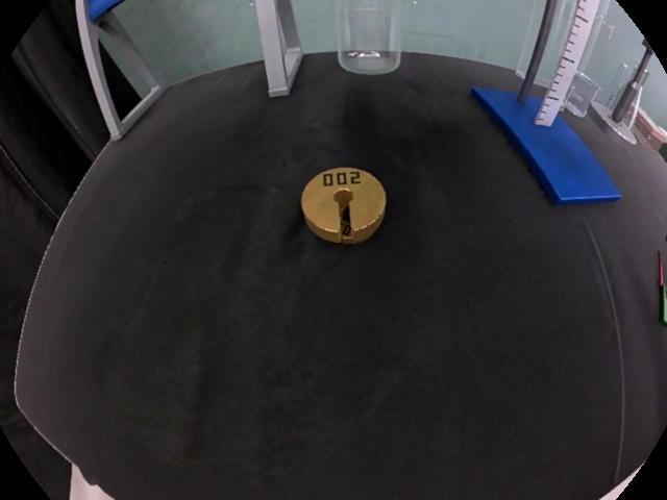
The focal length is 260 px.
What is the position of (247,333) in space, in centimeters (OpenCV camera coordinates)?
(-5.0, 4.9, 13.9)

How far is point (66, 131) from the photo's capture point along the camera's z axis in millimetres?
309

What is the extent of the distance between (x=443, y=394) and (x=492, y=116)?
0.895ft

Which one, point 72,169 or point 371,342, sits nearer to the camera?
point 371,342

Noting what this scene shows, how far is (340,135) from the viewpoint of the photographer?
0.217 m

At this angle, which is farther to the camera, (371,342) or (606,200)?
(606,200)

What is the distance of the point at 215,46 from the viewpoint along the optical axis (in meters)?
0.502

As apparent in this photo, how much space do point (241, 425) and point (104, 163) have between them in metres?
0.393

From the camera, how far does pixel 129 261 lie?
6.75 inches

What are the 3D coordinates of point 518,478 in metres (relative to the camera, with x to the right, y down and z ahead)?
(0.107, 0.132, 0.080)

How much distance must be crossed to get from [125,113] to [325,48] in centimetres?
52.5

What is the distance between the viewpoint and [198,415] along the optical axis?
116 millimetres

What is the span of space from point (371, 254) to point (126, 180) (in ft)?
0.936

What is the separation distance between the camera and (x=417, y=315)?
0.137 m

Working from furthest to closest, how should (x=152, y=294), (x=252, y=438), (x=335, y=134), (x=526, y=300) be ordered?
(x=335, y=134)
(x=152, y=294)
(x=526, y=300)
(x=252, y=438)

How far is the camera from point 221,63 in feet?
1.808

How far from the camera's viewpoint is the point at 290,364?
130 millimetres

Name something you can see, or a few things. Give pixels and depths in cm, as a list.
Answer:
- grey disc (595, 117): 11.3 cm
- mass (316, 203): 15.5 cm
- retort stand (524, 125): 20.1 cm
